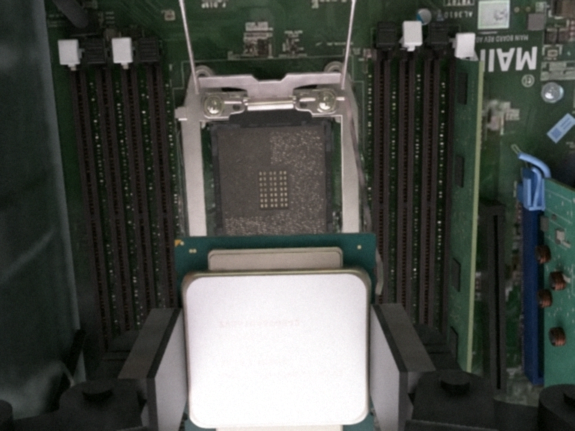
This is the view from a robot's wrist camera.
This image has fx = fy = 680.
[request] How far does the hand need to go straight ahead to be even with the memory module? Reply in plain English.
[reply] About 129 millimeters, forward only.
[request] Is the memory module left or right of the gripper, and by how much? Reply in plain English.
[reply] Around 78 millimeters right.
